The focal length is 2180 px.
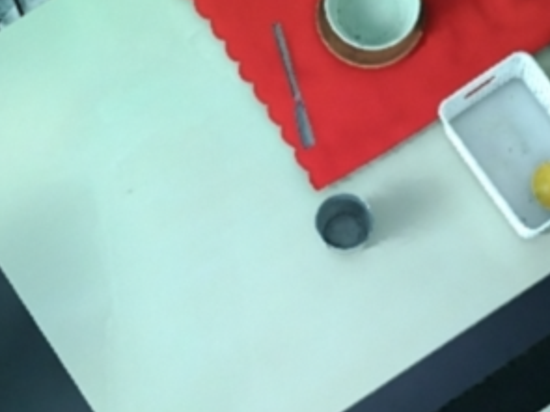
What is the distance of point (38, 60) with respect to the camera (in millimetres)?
3015

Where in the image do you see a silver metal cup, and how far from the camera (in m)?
[351, 213], 2.944 m

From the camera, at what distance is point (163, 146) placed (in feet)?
9.778

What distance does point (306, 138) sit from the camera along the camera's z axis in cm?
296.6

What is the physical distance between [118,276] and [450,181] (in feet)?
1.532

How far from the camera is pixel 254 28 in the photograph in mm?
3005

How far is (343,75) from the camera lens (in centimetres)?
298.5

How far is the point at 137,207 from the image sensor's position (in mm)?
2963

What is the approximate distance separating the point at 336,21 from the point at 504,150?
287 mm

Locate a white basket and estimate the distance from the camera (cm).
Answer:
[483,127], 296.3 cm

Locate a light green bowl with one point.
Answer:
[358,4]

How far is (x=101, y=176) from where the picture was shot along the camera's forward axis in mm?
2975

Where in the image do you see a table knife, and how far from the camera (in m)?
(299, 112), 2.975 m

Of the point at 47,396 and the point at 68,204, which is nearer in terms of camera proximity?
the point at 68,204

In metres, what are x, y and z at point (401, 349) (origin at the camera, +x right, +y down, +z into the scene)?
(0.169, 0.192, 2.904)

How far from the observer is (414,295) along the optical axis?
2920mm

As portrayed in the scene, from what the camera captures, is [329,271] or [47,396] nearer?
[329,271]

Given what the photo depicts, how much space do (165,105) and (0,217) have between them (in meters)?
0.270

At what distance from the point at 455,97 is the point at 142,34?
450 mm

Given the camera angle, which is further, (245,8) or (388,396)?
(388,396)

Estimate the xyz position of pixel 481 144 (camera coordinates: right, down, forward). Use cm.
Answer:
(28.1, -8.4, 295.8)
